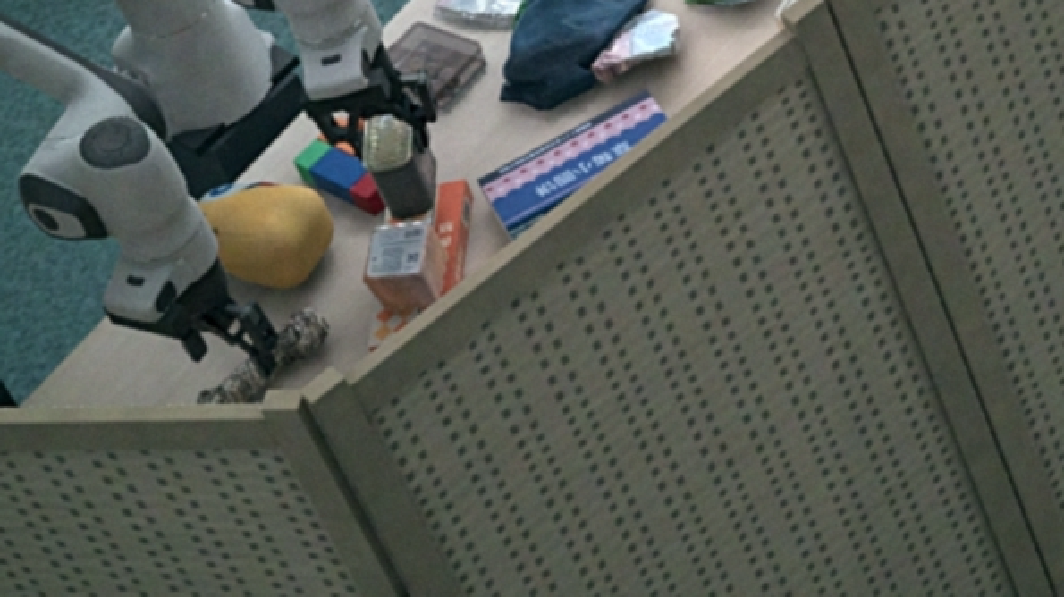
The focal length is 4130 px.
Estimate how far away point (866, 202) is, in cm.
319.0
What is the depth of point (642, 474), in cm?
317.5
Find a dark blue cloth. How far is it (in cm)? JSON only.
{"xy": [551, 31], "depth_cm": 464.0}
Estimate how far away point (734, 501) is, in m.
3.250
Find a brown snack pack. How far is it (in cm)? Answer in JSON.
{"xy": [417, 258], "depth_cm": 442.2}
